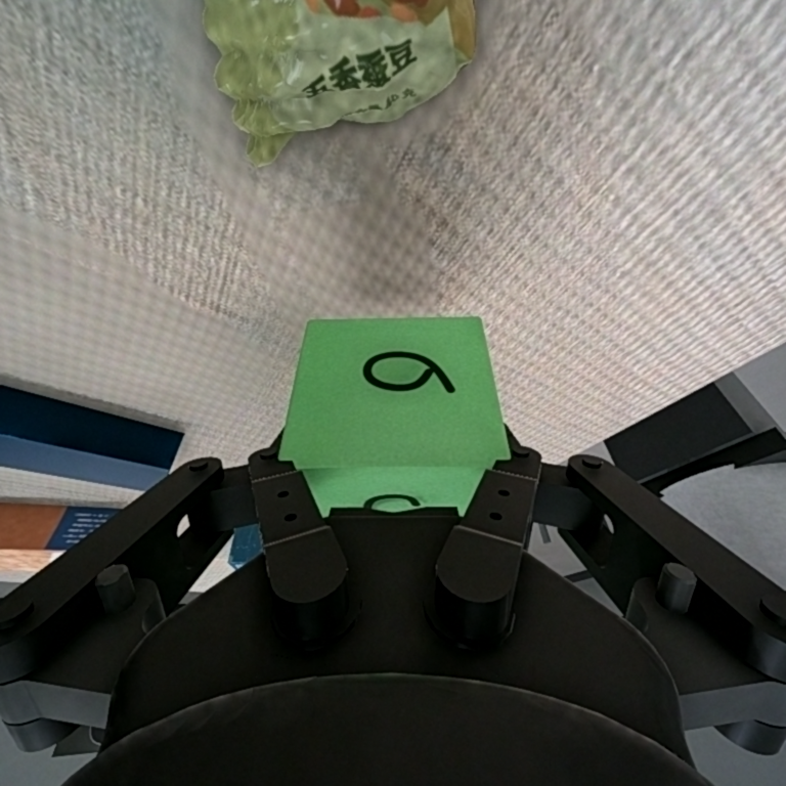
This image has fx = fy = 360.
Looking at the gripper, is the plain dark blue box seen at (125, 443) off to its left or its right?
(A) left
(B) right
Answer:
A
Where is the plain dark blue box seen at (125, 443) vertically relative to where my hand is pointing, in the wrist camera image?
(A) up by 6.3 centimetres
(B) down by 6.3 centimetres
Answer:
B
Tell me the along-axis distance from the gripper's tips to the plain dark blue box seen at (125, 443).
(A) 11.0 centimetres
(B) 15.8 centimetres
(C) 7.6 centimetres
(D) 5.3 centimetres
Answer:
A
